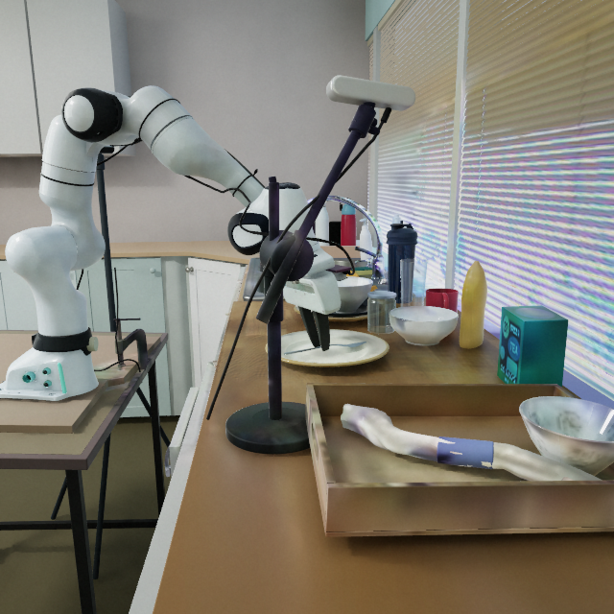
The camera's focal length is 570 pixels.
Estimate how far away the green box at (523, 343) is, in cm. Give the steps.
Actual size ≈ 12.0 cm
Edges: (499, 342), (565, 347)
Size in pixels = √((565 − 499)² + (347 − 342)²) = 66 px
Depth = focal length × actual size / size in pixels = 570 × 12.0 / 66 = 103.6 cm
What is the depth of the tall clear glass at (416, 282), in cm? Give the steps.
Actual size ≈ 6.7 cm
Edges: (401, 282), (425, 282)
Size in pixels = 425 − 401 = 24 px
Depth = focal length × actual size / size in pixels = 570 × 6.7 / 24 = 159.1 cm
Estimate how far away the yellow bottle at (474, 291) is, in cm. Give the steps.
Actual size ≈ 19.0 cm
Edges: (471, 348), (476, 261)
Size in pixels = √((476 − 471)² + (348 − 261)²) = 87 px
Depth = focal length × actual size / size in pixels = 570 × 19.0 / 87 = 124.5 cm
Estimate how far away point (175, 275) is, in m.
3.039
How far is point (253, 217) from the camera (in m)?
1.109
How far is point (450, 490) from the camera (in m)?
0.570
